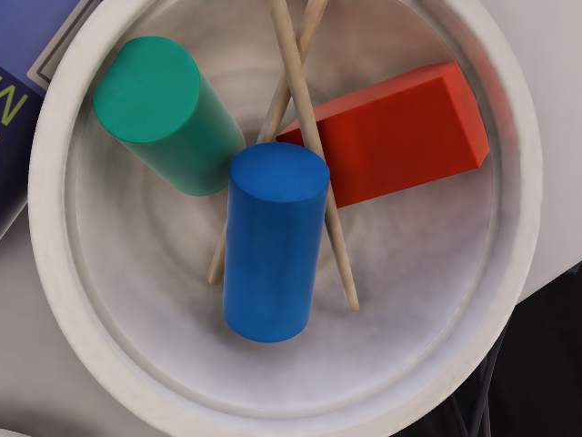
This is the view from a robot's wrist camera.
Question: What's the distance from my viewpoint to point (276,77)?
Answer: Point (276,77) sits about 11.1 in away.

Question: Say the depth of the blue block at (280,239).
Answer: 9.3 in from the camera.

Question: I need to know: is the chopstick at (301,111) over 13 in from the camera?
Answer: No

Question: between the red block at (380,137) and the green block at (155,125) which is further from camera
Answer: The red block is deeper.

